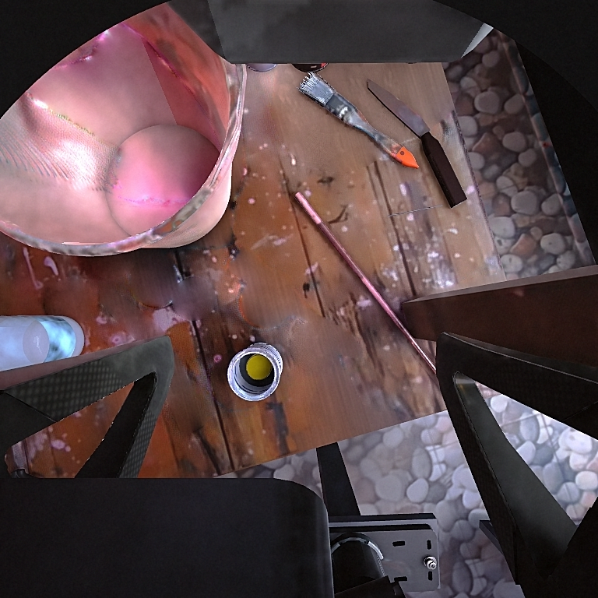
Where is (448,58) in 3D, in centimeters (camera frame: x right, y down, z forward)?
(1.2, -1.9, 2.5)

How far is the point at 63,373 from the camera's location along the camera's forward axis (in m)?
0.062

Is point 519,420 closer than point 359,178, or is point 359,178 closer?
point 359,178

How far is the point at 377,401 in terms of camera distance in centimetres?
39.7

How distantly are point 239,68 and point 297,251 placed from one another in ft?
0.841

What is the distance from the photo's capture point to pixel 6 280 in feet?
1.317

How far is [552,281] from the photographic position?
0.171 metres

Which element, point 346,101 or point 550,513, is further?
point 346,101

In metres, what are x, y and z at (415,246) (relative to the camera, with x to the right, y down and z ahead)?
(0.151, -0.068, 0.409)

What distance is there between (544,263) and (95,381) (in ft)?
4.640

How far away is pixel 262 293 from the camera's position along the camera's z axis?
404 millimetres

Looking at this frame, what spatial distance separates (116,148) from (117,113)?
0.145 feet

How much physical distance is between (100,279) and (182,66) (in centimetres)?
26.4

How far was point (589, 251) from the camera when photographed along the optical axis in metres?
1.135

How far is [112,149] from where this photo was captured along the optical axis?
40.3cm

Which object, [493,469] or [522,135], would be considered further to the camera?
[522,135]

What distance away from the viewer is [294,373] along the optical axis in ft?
1.307
